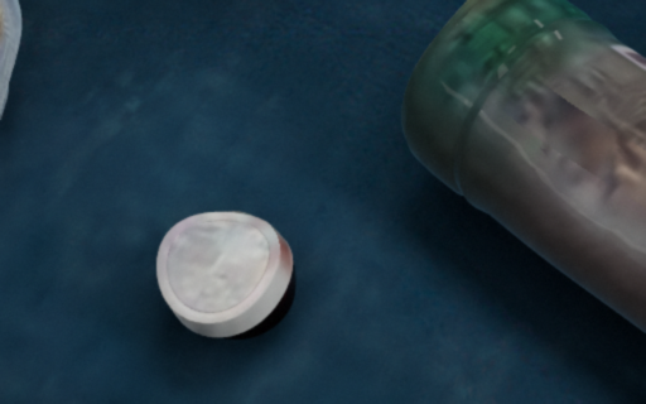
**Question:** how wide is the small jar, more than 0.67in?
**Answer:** yes

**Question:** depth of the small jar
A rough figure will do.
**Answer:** Roughly 25in.

